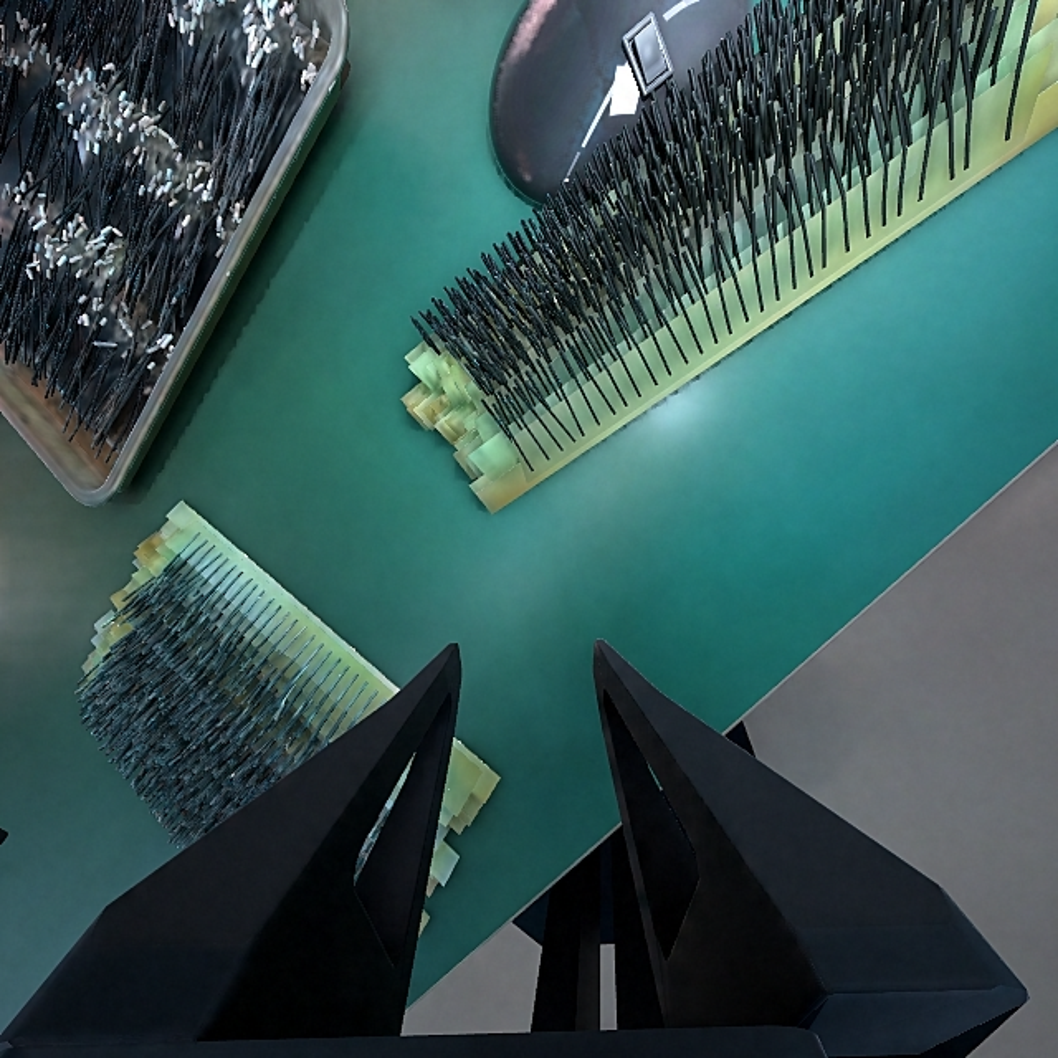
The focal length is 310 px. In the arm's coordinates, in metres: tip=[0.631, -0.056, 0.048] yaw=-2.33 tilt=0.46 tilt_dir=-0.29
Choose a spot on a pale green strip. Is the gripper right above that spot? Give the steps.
Pale green strip: at (867, 205)
Spot straight below the gripper: (558, 602)
Gap right in the picture ≈ 0.147 m
Gap up in the picture ≈ 0.184 m
Picture right, in the arm's axes = (cos(yaw), sin(yaw)) = (cos(-2.33), sin(-2.33)) = (-0.688, -0.725)
Picture up, in the arm's axes = (-sin(yaw), cos(yaw)) = (0.725, -0.688)
Move = gap right · picture right + gap up · picture up = 0.147 · (-0.688, -0.725) + 0.184 · (0.725, -0.688) = (0.032, -0.233) m
Goal = tip + move = (0.631, -0.056) + (0.032, -0.233) = (0.663, -0.289) m
Length of the move = √(0.032² + (-0.233)²) = 0.235 m
Lined up (within 0.02 m)? 0.235 ≥ 0.02, so no
